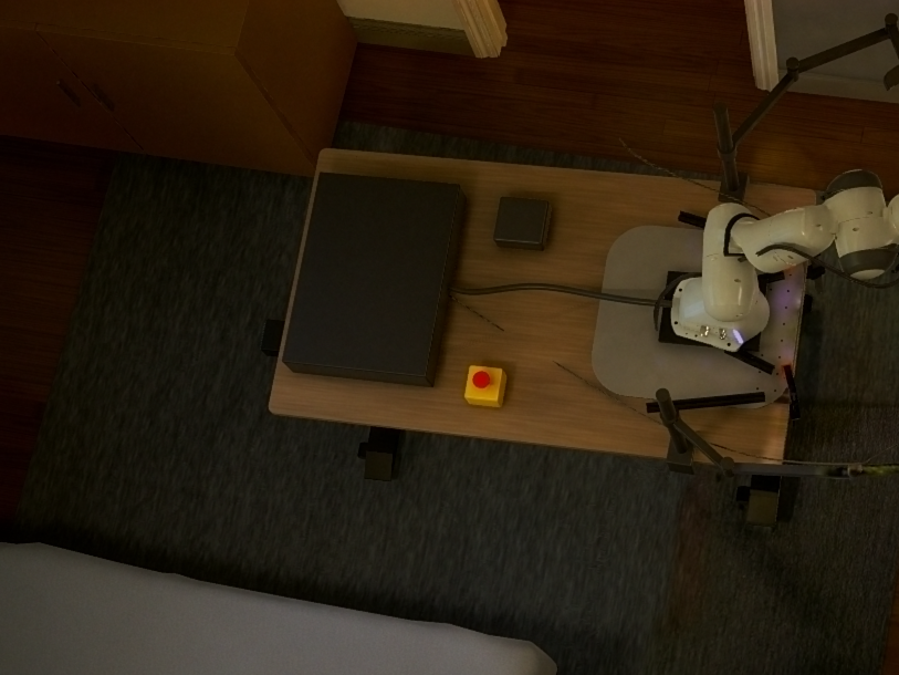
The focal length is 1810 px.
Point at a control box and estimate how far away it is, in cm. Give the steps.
Location: (397, 315)
Endpoints: (356, 379), (392, 178)
Apparent span = sqrt((392 - 356)**2 + (379 - 178)**2) = 204 px
True span ~ 49.2 cm
Distance from the camera = focal length * true span / apparent span = 1810 * 49.2 / 204 = 436.5 cm
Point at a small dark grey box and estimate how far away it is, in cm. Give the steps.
Location: (520, 215)
Endpoints: (496, 221), (548, 226)
Apparent span = sqrt((548 - 496)**2 + (226 - 221)**2) = 52 px
True span ~ 12.3 cm
Distance from the camera = focal length * true span / apparent span = 1810 * 12.3 / 52 = 428.1 cm
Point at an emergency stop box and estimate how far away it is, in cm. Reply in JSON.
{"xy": [479, 391], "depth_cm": 416.8}
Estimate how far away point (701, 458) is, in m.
4.11
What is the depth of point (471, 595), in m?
4.88
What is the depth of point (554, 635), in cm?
481.4
